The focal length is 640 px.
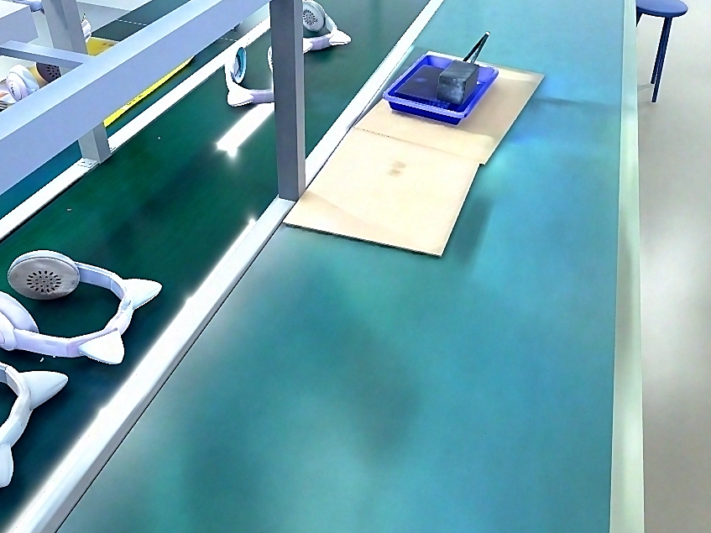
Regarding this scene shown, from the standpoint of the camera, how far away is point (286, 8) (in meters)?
1.022

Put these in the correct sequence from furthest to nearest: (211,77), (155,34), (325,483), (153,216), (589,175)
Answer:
(211,77)
(589,175)
(153,216)
(325,483)
(155,34)

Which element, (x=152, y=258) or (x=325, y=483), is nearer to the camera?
(x=325, y=483)

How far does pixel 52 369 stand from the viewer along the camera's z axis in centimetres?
92.0

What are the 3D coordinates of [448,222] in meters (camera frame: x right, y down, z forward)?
(0.177, -0.084, 1.210)

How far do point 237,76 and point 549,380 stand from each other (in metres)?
1.158

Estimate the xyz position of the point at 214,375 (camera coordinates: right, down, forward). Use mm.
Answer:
(-201, 156, 915)

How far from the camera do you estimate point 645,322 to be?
2.077 m

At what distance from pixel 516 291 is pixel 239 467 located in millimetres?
541

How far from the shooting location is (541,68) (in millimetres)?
1813

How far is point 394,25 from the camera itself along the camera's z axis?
2040mm

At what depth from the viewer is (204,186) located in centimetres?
129.4

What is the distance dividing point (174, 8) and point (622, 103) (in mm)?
1388

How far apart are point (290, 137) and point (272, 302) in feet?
1.052

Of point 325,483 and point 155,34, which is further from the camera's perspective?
point 325,483

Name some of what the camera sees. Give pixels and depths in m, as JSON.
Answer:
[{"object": "dark grey block", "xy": [456, 82], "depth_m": 1.459}, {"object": "beige board", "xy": [488, 127], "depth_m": 1.510}]

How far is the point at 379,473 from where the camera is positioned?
31.47 inches

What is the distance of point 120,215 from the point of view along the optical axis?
121.0 centimetres
